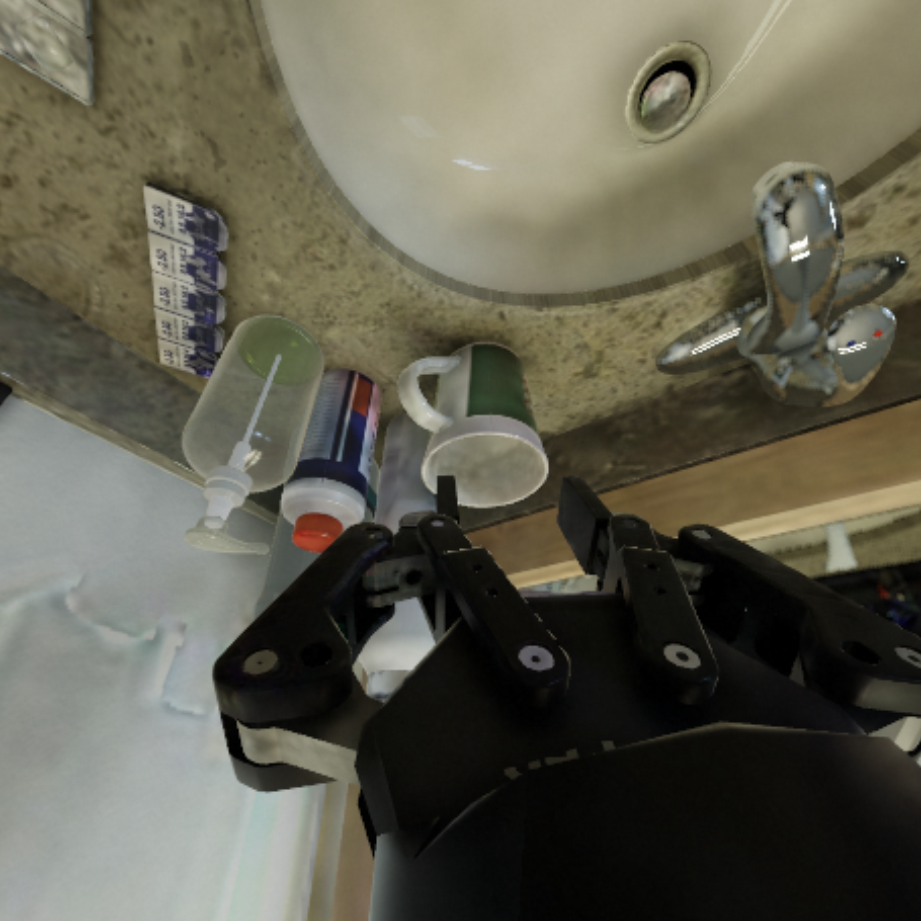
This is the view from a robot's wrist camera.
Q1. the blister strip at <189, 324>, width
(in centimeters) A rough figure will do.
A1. Close to 5 centimeters.

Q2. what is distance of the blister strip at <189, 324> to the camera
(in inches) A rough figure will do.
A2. About 13 inches from the camera.

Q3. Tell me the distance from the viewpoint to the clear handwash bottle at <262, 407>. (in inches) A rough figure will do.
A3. 11 inches.

